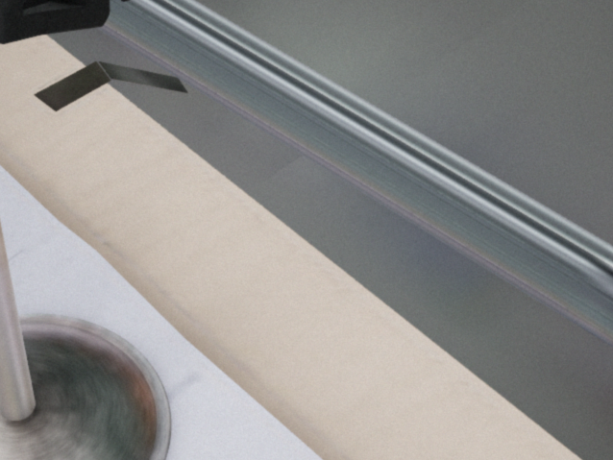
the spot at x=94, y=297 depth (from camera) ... 0.899 metres.
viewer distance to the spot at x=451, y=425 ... 0.868 metres.
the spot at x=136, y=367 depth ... 0.863 metres.
